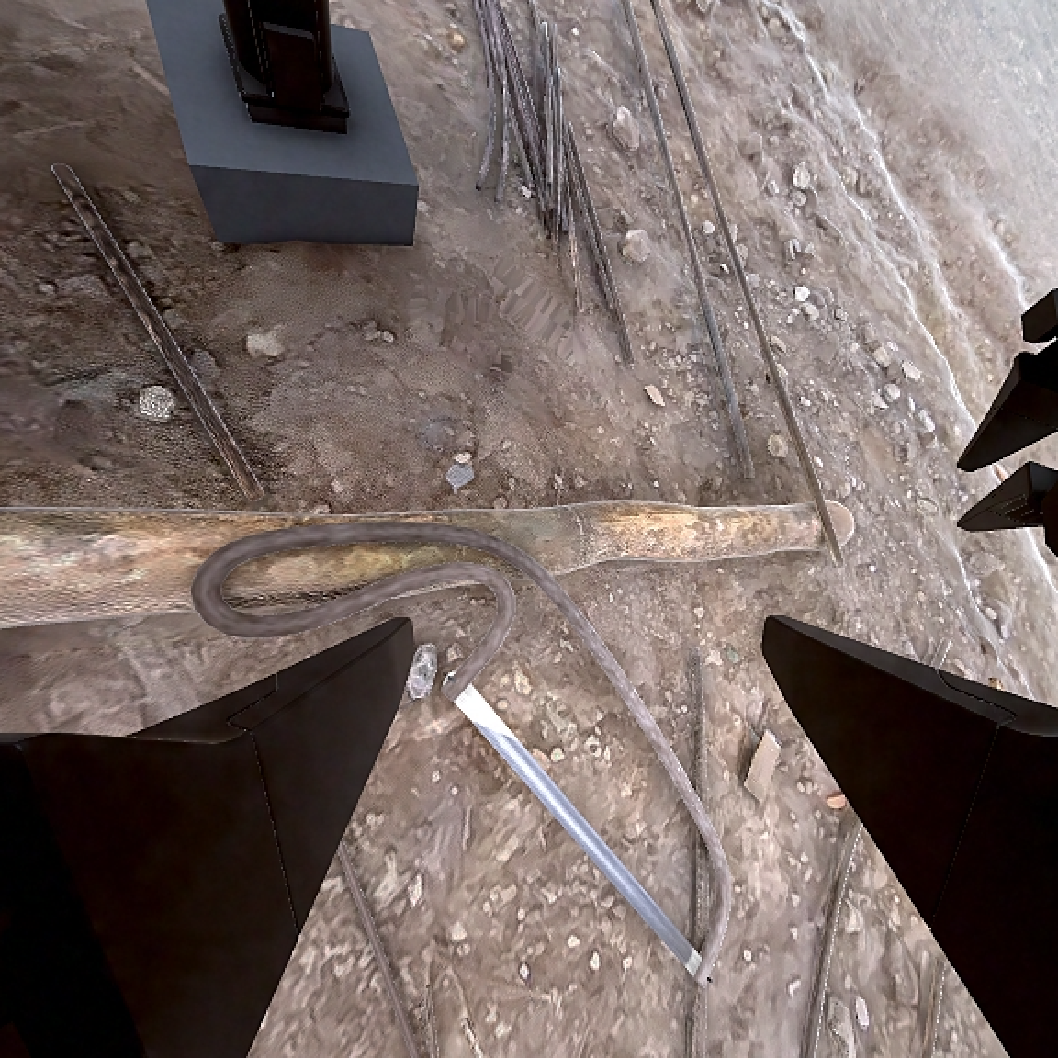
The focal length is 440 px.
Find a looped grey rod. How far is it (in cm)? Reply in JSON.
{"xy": [401, 585], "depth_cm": 22.2}
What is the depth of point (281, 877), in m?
0.062
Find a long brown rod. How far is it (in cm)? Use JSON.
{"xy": [664, 26], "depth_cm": 52.1}
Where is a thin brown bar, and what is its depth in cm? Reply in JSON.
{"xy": [87, 215], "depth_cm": 29.2}
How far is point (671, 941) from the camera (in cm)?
30.2
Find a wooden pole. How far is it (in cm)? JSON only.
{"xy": [135, 572], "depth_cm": 17.6}
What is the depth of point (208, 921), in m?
0.050
